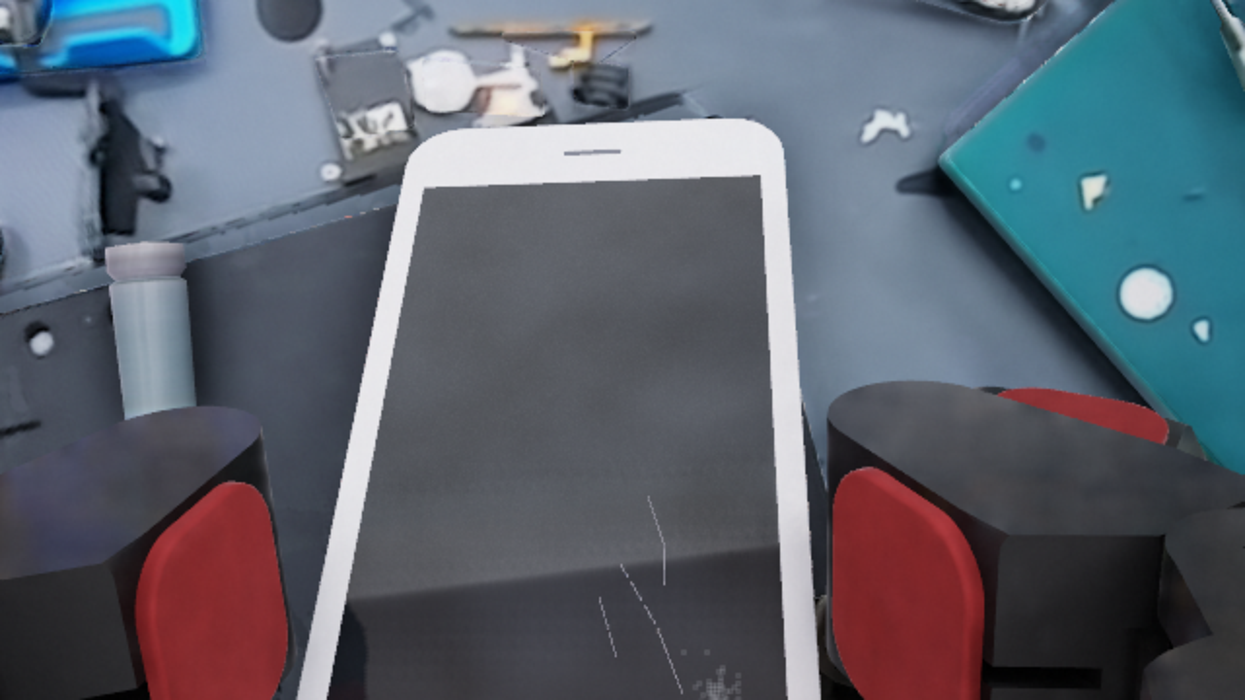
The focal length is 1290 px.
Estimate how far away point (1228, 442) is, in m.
0.267
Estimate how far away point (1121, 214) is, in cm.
26.8
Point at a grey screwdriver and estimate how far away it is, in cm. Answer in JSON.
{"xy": [156, 331], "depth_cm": 27.4}
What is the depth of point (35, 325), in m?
0.289
